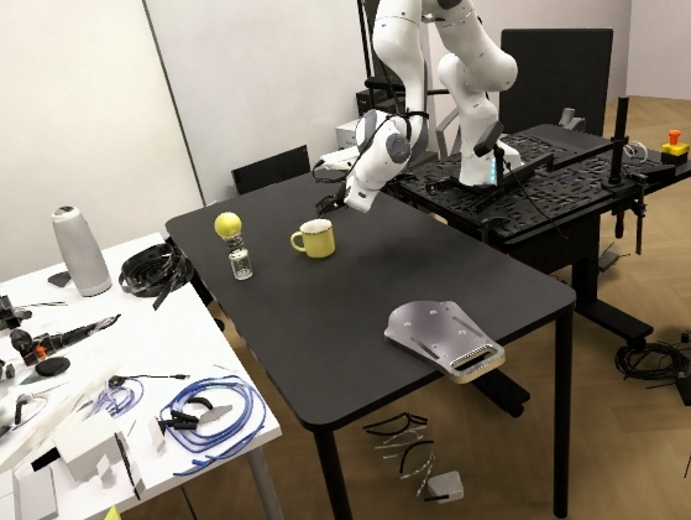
**Question:** Distance of the black strap roll located at (147, 270) from the lens?
A: 0.44 m B: 1.80 m C: 0.89 m
**Answer:** B

**Question:** If you measured straight from the grey speaker located at (88, 256) to the black strap roll located at (147, 270) with a ruler, what would you get?
A: 0.57 m B: 0.10 m C: 0.32 m D: 0.17 m
**Answer:** D

**Question:** How far away does the grey speaker located at (88, 256) sit from the point where this was shot?
A: 3.12 m B: 0.93 m C: 1.71 m D: 5.69 m
**Answer:** C

**Question:** Distance from camera: which is greater, the yellow enamel mug located at (315, 238) or the metal plate located at (433, 344)?
A: the metal plate B: the yellow enamel mug
**Answer:** B

**Question:** Range to the blue cable coil located at (234, 426)?
A: 7.76 m B: 2.18 m C: 1.16 m D: 4.11 m
**Answer:** C

